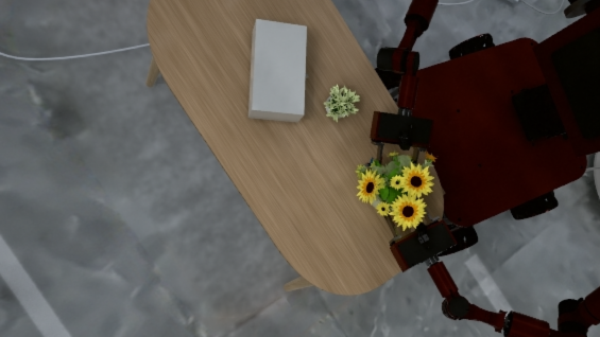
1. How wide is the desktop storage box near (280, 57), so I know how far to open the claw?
0.14 m
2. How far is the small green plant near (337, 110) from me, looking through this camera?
1.44 m
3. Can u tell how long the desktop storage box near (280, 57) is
0.26 m
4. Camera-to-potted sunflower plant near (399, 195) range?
1.39 m
